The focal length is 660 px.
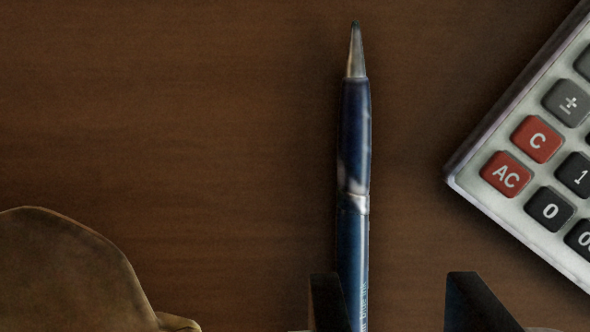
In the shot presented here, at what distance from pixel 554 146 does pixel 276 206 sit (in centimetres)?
8.8

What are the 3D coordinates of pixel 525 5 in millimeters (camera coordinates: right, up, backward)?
(72, 50, -204)

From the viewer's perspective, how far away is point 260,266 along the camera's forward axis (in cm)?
21.9

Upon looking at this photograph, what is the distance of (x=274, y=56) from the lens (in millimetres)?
204

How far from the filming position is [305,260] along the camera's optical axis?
22.0cm

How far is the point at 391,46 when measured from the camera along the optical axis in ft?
0.673

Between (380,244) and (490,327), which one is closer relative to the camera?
(490,327)

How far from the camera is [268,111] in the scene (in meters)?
0.208

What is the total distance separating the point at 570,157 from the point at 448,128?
3.7cm

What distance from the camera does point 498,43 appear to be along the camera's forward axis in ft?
0.677

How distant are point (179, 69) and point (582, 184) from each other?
12.9 centimetres

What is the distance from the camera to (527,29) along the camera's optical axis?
0.206 meters

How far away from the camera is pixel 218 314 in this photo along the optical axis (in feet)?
0.730

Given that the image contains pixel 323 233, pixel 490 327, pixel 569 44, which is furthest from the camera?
pixel 323 233

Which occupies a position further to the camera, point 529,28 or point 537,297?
point 537,297

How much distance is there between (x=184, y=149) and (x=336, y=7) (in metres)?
0.065

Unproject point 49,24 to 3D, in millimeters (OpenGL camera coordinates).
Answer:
(-74, 43, -199)
